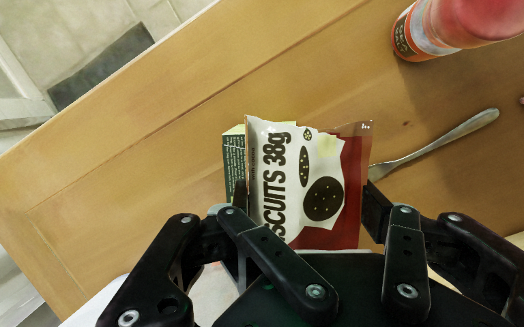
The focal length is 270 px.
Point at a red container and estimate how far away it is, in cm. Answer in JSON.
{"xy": [420, 35], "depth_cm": 21.6}
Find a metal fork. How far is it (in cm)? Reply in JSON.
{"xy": [479, 119], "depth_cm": 28.2}
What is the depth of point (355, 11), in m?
0.277
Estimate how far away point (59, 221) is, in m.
0.400
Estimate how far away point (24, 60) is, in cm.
130.1
